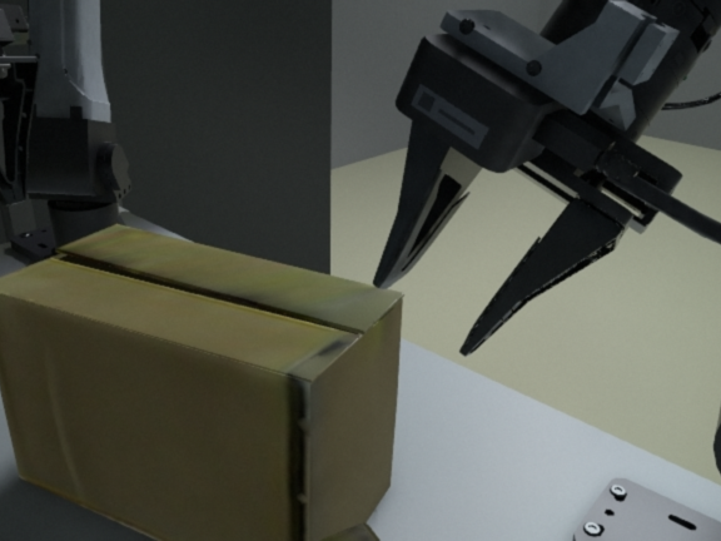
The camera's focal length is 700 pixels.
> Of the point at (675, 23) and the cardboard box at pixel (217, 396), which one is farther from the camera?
The cardboard box at pixel (217, 396).
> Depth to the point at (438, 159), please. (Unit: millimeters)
271 mm.
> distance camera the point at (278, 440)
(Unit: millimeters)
316 mm.
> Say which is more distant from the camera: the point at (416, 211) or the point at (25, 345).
The point at (25, 345).
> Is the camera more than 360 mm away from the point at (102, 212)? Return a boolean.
True
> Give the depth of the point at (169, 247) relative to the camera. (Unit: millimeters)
427 mm.
